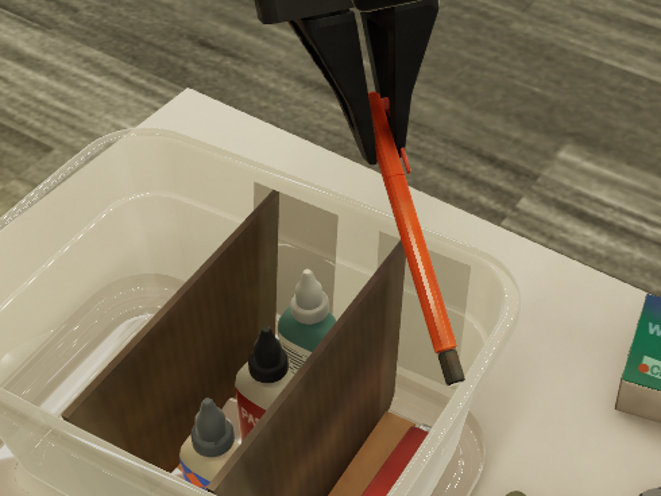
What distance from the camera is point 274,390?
61.5 centimetres

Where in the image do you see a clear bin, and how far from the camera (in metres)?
(111, 239), 0.703 metres

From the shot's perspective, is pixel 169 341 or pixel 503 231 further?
pixel 503 231

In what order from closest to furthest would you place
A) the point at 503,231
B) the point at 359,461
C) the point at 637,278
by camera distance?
the point at 359,461, the point at 503,231, the point at 637,278

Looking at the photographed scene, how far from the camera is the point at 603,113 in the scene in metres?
2.033

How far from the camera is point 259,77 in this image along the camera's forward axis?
7.047ft

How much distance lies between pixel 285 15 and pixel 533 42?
1.821 meters

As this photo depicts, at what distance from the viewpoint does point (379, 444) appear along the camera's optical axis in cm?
67.1

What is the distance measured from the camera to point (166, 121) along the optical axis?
89.9 cm

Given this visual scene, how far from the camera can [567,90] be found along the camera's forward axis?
6.835ft

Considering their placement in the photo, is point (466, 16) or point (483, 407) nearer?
point (483, 407)

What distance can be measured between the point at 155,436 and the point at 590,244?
1286 mm

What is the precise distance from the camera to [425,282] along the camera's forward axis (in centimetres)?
48.1

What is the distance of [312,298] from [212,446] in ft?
0.326

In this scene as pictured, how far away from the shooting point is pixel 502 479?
66.0 cm

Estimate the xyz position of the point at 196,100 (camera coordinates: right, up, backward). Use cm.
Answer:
(-10.5, 11.7, -91.7)

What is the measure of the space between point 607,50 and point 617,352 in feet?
5.098

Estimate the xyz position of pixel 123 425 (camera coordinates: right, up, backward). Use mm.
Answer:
(-103, -89, -596)
